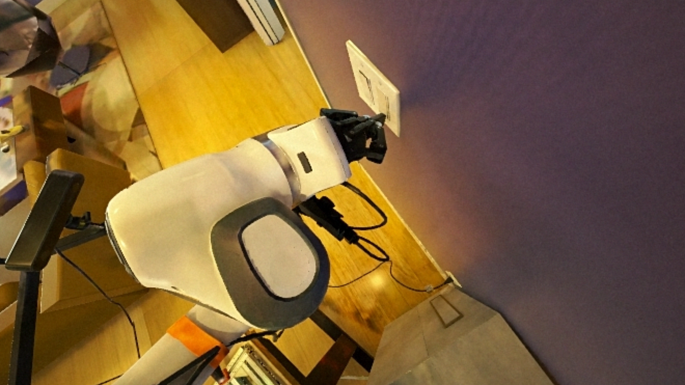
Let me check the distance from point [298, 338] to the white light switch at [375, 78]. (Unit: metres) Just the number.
1.549
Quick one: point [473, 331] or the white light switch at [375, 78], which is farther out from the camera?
point [473, 331]
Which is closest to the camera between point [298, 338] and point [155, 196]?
point [155, 196]
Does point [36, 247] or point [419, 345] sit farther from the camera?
point [419, 345]
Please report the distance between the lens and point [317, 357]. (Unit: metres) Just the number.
1.365
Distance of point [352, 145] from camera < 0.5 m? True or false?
true
